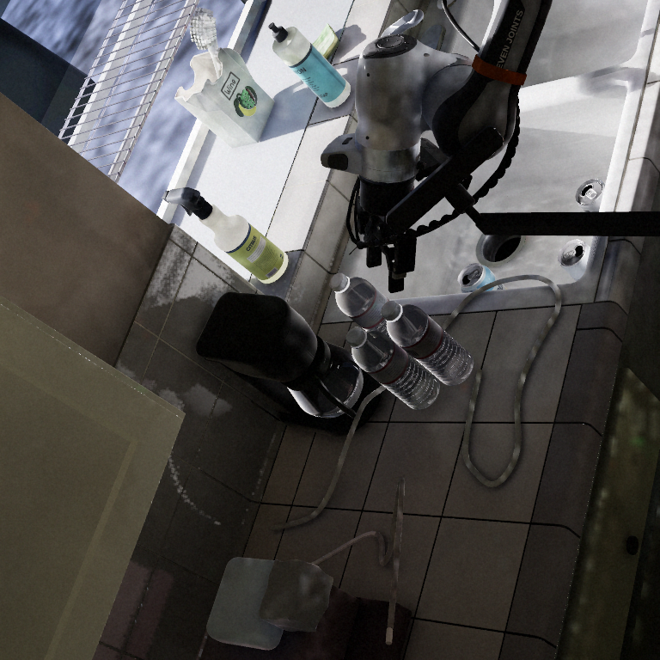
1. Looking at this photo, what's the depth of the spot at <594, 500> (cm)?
156 cm.
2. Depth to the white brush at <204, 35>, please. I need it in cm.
216 cm.
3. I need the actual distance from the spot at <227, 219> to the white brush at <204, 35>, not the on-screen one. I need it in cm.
45 cm.
